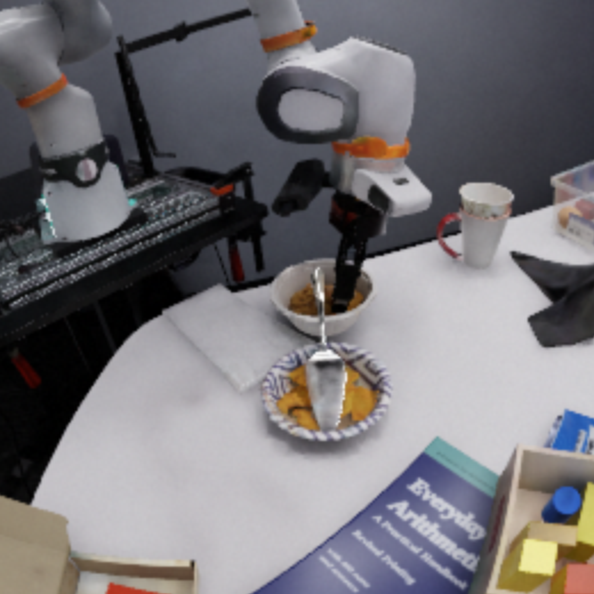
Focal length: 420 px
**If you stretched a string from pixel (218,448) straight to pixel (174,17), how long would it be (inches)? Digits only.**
57.9

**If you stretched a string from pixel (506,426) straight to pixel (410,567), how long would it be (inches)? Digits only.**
8.5

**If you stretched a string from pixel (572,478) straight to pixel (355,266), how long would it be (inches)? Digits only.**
13.1

